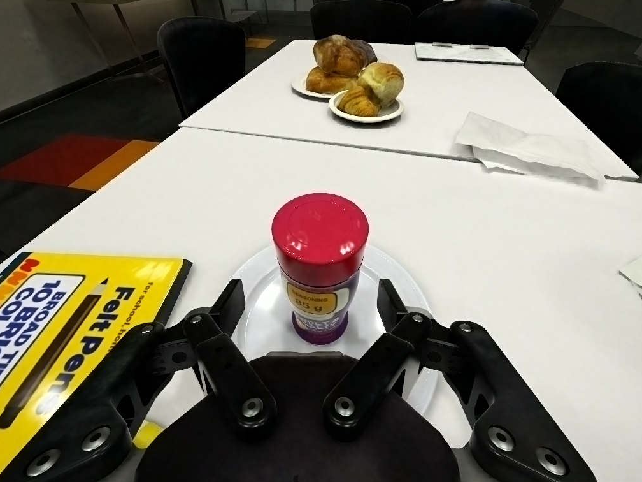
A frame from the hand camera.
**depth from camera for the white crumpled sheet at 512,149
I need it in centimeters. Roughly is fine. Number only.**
39

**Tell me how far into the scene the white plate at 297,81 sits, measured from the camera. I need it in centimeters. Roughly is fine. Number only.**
58

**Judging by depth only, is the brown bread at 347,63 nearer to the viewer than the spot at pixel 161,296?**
No

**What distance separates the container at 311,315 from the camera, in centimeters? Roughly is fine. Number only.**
15

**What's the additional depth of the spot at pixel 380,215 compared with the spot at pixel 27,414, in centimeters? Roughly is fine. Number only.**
14

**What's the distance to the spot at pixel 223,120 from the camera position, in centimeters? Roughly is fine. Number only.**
47

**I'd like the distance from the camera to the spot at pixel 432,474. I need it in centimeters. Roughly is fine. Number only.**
6

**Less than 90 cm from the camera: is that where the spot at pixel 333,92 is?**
Yes

